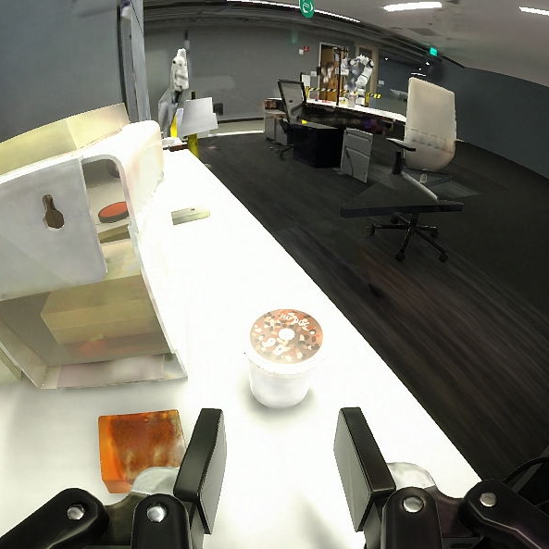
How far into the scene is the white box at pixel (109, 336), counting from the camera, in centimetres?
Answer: Its depth is about 15.0 centimeters.
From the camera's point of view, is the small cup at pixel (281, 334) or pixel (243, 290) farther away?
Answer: My answer is pixel (243, 290).
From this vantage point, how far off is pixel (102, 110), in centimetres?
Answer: Somewhere near 10.8 centimeters.
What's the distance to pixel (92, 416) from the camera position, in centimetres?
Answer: Pixel (92, 416) sits about 13.8 centimeters away.
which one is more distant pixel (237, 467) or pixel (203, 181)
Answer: Pixel (203, 181).
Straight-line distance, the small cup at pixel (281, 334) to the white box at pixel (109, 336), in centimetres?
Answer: About 10.4 centimeters.
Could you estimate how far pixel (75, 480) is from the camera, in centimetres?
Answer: I'd estimate 10.3 centimeters.
